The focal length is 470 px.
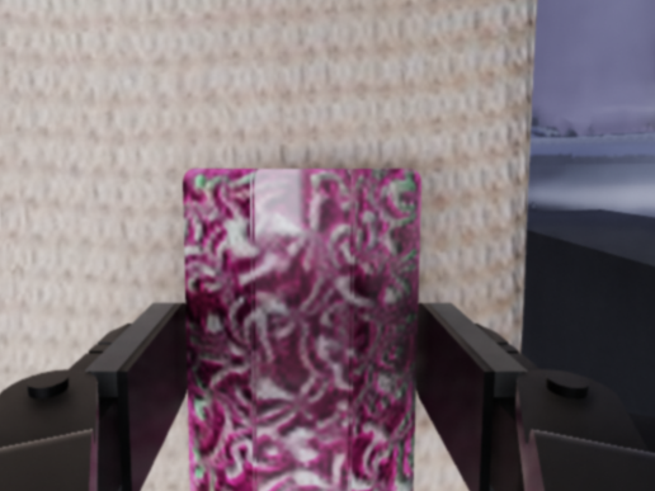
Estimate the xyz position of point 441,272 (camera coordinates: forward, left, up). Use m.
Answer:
(0.151, -0.035, -0.007)

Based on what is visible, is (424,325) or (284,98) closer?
(424,325)

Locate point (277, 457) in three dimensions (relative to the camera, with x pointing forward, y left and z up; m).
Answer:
(0.104, 0.011, -0.045)

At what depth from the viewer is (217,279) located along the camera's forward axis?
100 millimetres

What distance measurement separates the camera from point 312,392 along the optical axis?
0.102m

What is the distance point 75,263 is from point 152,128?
0.049m

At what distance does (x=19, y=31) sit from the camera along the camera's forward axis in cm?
12.8

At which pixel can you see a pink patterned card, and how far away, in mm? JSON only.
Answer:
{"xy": [320, 409], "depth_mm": 103}

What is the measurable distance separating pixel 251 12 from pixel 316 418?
0.112 m

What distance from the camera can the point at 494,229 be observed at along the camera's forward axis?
15.0 cm

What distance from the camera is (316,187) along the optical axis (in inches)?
3.69

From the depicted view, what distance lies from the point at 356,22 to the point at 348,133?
3.3 cm

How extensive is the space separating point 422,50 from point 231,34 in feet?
0.189

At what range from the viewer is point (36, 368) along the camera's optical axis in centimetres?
14.7

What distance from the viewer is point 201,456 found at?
109 mm

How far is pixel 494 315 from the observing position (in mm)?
155

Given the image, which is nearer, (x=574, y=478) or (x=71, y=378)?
(x=574, y=478)

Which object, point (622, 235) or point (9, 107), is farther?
point (622, 235)
